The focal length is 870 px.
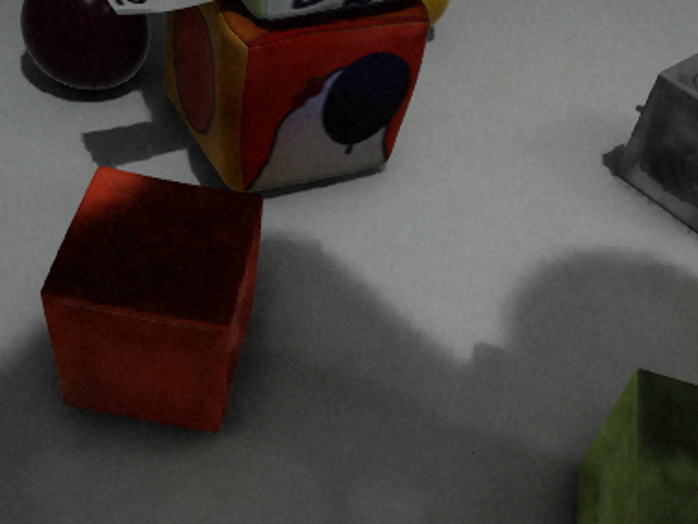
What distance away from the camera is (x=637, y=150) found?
38.8 cm

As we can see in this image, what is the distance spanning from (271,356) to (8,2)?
24.4 centimetres

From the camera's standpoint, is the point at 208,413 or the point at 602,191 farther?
the point at 602,191

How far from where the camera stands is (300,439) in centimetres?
27.8

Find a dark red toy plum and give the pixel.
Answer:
(65,28)

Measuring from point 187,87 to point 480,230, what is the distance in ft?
0.434

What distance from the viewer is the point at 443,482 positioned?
10.83 inches

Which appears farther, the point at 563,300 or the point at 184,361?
the point at 563,300

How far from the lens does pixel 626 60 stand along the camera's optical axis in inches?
18.62

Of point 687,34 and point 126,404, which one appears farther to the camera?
point 687,34

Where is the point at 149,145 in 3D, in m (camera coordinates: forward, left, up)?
(0.367, 0.084, 0.049)

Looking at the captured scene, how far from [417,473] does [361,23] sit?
0.521 ft

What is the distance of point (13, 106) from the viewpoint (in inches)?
14.60

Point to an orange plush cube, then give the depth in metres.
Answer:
(261, 74), 0.305 metres

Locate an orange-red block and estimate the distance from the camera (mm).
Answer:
(163, 273), 252 mm

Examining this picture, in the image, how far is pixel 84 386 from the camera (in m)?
0.269

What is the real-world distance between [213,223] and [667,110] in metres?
0.208

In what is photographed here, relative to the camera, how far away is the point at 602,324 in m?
0.334

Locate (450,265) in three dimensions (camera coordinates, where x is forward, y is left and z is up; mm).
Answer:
(344, -40, -2)

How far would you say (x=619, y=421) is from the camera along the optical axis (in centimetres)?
26.1
